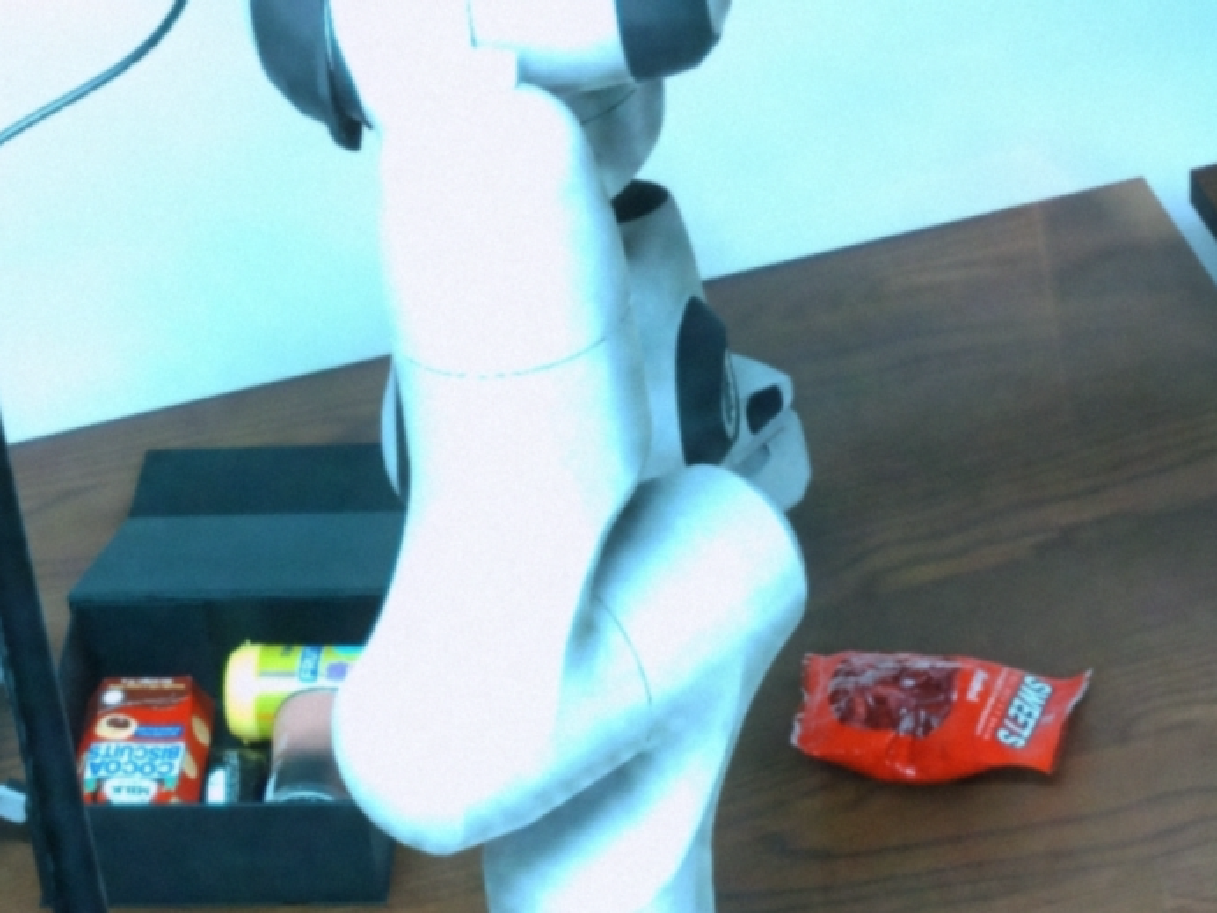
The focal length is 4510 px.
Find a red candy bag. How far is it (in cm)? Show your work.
Pixel: (932, 701)
Opposite edges: (798, 708), (1067, 731)
Span in the image = √((1067 - 798)² + (731 - 708)²) = 270 px
True span ≈ 15.6 cm
Depth = focal length × true span / span in the image = 4510 × 15.6 / 270 = 260.6 cm
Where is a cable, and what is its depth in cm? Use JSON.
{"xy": [97, 80], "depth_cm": 185.1}
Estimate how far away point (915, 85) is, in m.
3.006
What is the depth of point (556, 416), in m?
1.986
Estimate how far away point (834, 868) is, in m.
2.531
